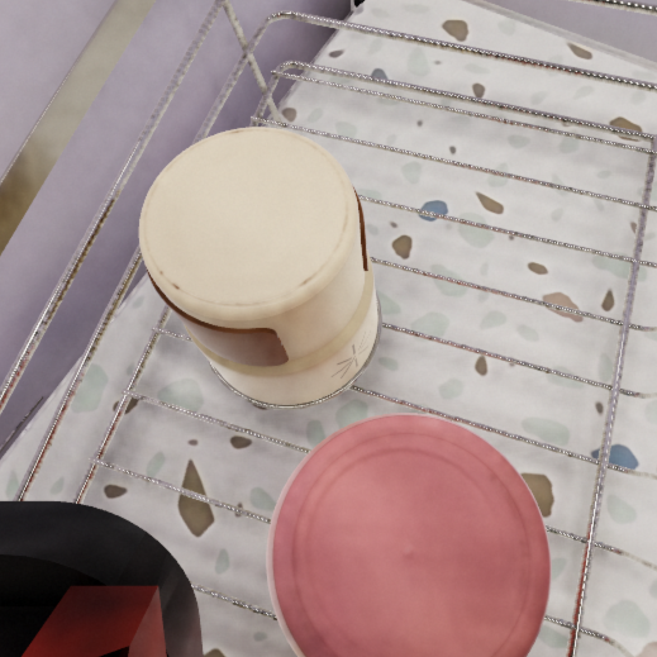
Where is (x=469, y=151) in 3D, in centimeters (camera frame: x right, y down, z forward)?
(7.6, -9.6, 29.6)

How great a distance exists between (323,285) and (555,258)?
165mm

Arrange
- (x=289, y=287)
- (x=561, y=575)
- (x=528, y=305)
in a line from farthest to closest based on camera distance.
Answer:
(x=528, y=305) → (x=561, y=575) → (x=289, y=287)

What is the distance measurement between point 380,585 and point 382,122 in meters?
0.26

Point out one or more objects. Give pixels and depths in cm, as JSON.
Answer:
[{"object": "cream cup", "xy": [291, 251], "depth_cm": 15.4}, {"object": "pink cup", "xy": [369, 584], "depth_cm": 10.0}, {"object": "dish rack", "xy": [99, 47], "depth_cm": 19.0}]

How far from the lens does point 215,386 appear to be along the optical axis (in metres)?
0.26

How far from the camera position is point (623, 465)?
9.08 inches

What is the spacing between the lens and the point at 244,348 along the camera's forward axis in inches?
6.60

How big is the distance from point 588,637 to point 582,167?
0.729 feet

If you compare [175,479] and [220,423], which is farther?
[175,479]

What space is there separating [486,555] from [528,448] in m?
0.15

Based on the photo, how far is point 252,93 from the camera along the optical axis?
34.4 cm

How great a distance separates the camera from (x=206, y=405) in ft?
0.84

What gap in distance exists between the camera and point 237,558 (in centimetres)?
23.2

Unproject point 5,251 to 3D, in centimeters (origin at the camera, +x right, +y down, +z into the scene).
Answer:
(-14.0, -3.4, 24.7)

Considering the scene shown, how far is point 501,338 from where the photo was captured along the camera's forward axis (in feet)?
0.84

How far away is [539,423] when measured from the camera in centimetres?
24.0

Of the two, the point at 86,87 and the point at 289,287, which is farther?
the point at 86,87
